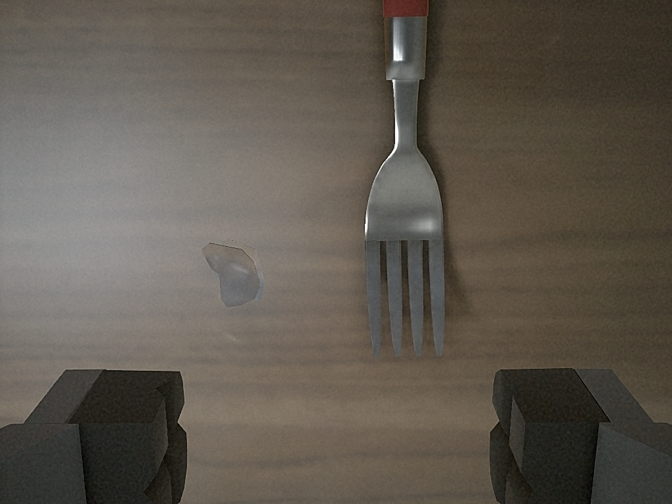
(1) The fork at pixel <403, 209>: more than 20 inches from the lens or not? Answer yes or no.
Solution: no
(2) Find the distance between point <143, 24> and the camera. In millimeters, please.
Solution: About 234 millimeters.
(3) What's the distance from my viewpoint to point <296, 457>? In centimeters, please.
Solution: The camera is 27.4 centimeters from point <296, 457>.
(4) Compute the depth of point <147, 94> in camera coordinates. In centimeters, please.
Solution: Estimated at 24.0 centimeters.
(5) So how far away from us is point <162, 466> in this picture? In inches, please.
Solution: Roughly 3.8 inches.
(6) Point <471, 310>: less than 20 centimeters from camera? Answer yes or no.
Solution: no
